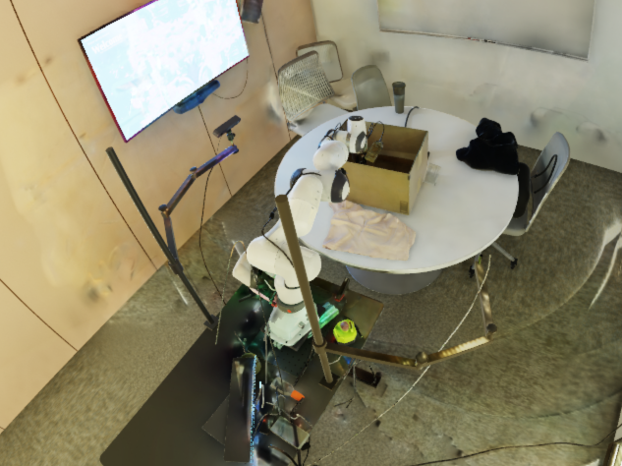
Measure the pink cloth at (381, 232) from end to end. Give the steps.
True span ≈ 40.9 cm
Endpoints: (331, 223), (414, 238)
Apparent span = √((414 − 331)² + (238 − 223)²) = 84 px
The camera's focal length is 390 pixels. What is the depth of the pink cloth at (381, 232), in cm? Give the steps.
Depth = focal length × true span / apparent span = 390 × 40.9 / 84 = 189.9 cm
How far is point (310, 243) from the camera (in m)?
1.806
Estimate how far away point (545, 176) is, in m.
1.859
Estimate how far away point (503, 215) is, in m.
1.677
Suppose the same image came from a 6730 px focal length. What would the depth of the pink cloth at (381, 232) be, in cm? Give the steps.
Depth = focal length × true span / apparent span = 6730 × 40.9 / 84 = 3276.9 cm
